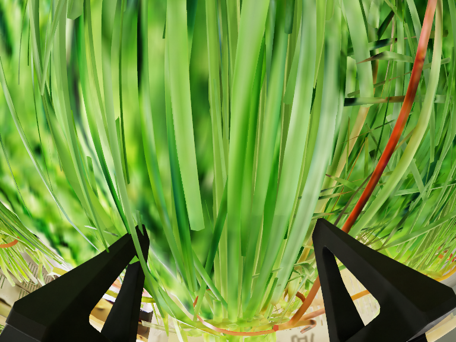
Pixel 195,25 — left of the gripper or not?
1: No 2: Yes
2
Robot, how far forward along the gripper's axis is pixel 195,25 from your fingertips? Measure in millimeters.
18 millimeters.
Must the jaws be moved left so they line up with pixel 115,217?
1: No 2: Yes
2
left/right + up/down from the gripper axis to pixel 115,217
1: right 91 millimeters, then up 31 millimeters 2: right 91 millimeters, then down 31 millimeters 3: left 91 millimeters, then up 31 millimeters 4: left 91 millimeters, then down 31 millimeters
4
